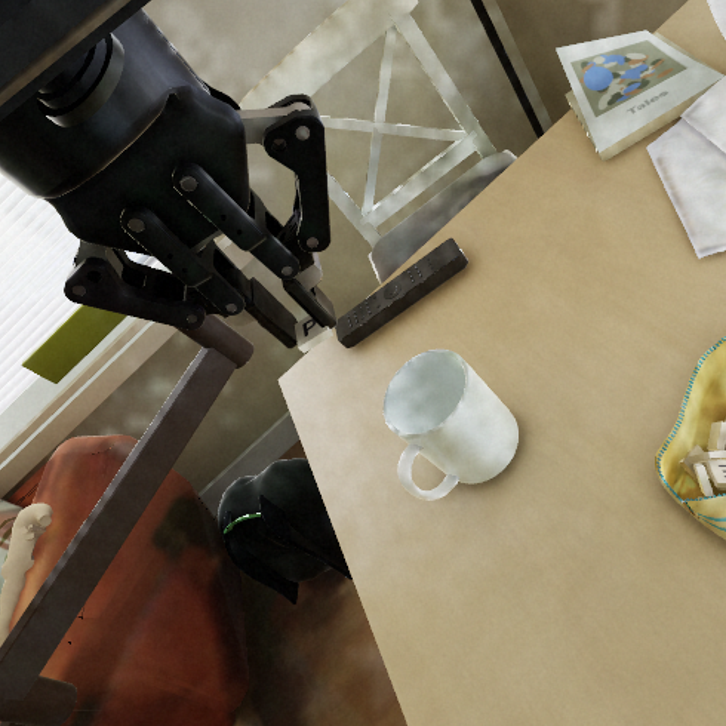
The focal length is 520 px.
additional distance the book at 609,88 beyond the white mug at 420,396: 13.2cm
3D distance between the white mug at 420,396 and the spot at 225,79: 107.5cm
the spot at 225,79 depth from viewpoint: 119.3cm
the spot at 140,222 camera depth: 19.9cm
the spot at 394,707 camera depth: 116.3cm
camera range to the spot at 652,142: 53.3cm
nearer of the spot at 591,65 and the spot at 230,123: The spot at 230,123
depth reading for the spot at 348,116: 133.0cm
